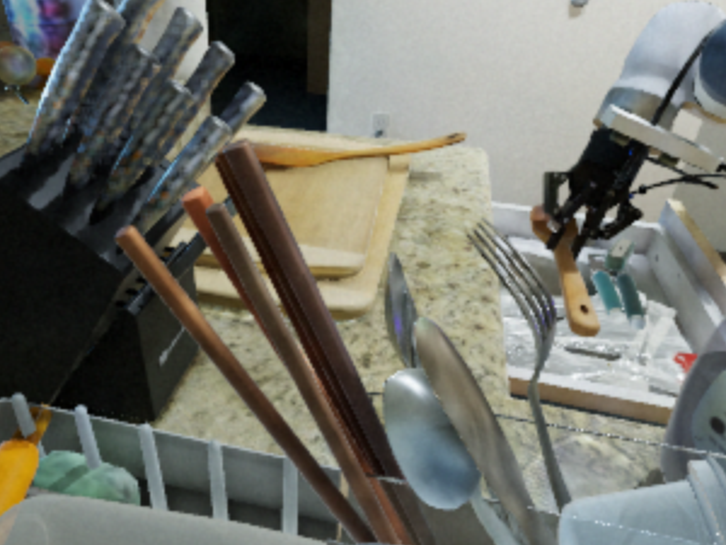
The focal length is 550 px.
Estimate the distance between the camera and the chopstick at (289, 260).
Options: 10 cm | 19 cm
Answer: 19 cm
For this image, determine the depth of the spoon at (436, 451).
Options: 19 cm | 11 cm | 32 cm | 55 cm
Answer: 19 cm
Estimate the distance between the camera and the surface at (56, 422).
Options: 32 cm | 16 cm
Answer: 32 cm
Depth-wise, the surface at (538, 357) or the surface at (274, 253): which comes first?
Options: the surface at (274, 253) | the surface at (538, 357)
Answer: the surface at (274, 253)
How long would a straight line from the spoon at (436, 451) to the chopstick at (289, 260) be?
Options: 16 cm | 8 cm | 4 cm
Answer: 8 cm
